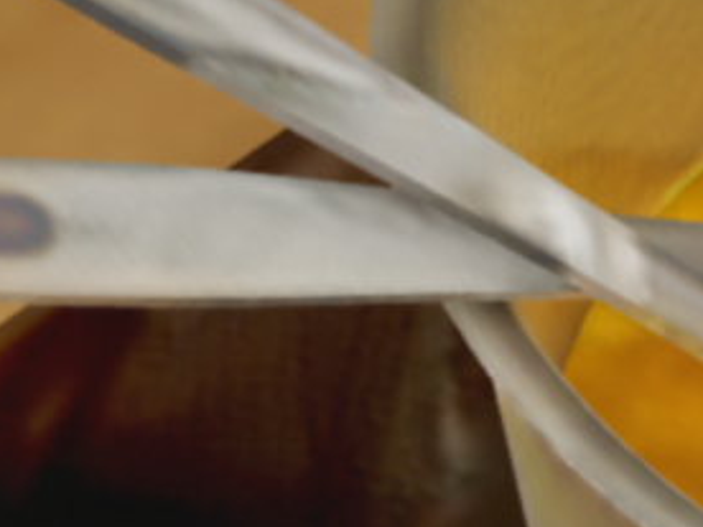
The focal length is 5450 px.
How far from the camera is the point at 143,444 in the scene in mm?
712

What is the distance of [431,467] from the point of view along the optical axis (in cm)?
70.8

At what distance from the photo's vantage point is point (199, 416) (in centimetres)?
71.4

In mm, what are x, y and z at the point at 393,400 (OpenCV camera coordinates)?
(6, 18, 715)

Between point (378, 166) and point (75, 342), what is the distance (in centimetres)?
16.1

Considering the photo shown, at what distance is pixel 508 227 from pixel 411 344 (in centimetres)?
14.3

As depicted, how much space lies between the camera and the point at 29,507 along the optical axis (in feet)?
2.31

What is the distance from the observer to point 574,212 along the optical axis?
1.934 feet

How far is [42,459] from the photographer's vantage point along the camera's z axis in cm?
71.1

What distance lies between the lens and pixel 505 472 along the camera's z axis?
2.321 feet

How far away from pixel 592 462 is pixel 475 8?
8.3 centimetres

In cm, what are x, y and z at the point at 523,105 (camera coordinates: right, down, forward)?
(2.1, -1.9, 65.6)

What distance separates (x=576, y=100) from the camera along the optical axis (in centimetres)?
67.3

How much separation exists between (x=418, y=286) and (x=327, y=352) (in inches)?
6.08

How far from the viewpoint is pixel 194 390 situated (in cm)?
71.7

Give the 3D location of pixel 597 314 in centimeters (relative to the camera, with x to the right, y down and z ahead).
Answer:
(3.1, 0.6, 69.4)
